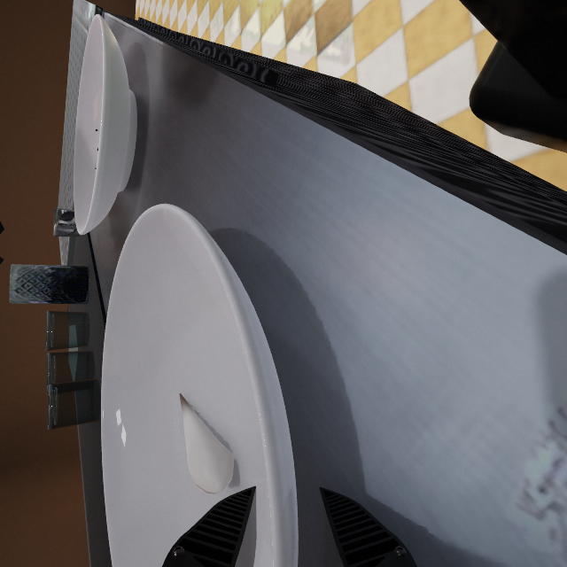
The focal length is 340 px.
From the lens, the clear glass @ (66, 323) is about 75.0 cm away.
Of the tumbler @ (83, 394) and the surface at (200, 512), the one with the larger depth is the tumbler @ (83, 394).
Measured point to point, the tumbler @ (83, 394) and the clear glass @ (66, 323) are 20.0 cm apart.
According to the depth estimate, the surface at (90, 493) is 69.4 cm from the camera.
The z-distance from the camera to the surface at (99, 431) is 63.5 cm.
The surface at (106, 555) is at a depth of 55.4 cm.
